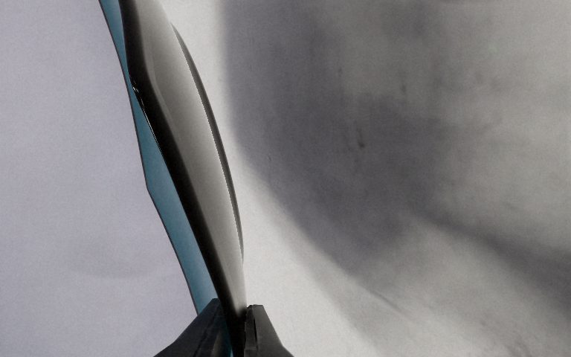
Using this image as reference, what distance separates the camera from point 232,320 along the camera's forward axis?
0.110 m

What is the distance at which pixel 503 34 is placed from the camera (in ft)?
0.343

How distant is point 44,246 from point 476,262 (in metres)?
0.426

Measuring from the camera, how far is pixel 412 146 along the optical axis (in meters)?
0.146

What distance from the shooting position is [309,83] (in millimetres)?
192

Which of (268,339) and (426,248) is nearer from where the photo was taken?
(268,339)

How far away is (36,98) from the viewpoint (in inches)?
16.01

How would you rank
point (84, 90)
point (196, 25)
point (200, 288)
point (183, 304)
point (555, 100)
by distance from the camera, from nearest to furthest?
point (555, 100) → point (200, 288) → point (196, 25) → point (84, 90) → point (183, 304)

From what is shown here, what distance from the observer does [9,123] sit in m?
0.400

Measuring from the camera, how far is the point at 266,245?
1.039ft

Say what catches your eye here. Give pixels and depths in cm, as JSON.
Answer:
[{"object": "teal square plate", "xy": [153, 90], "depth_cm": 7.7}]

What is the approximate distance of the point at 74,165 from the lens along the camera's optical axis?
43.2cm

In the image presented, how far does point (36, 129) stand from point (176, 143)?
0.396 meters

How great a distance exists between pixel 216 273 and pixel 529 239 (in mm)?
84

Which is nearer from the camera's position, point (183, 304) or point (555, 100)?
point (555, 100)

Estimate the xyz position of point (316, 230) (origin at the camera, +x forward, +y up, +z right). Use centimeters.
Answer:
(23.3, -2.8, 1.7)

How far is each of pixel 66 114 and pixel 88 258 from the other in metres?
0.151

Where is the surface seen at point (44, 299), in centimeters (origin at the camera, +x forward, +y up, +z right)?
(44.3, -12.4, -24.7)
